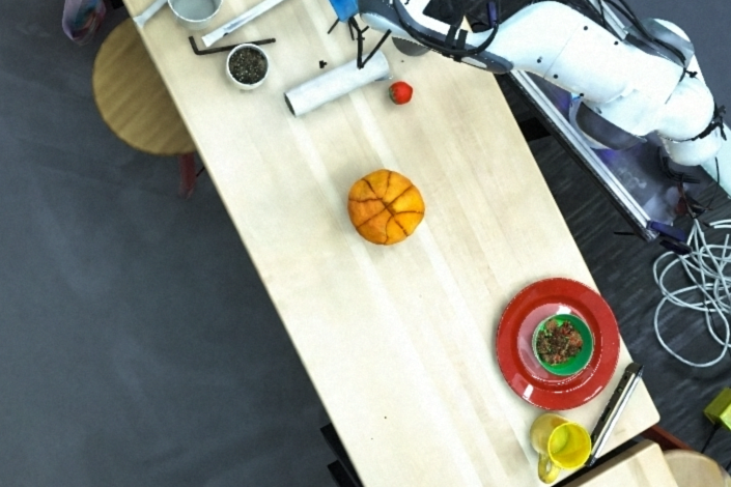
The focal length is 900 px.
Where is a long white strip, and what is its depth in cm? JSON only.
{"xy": [211, 38], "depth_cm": 170.1}
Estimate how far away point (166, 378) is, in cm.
260.3
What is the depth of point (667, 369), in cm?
284.8
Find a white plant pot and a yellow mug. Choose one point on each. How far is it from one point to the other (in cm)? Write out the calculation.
White plant pot: at (239, 63), depth ≈ 168.9 cm
Yellow mug: at (546, 429), depth ≈ 171.0 cm
Offset across the image ≈ 90.4 cm
Depth offset = 171.0 - 168.9 = 2.1 cm
Straight-line distance = √(offset across the image² + depth offset²) = √(90.4² + 2.1²) = 90.4 cm
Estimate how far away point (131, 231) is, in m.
2.620
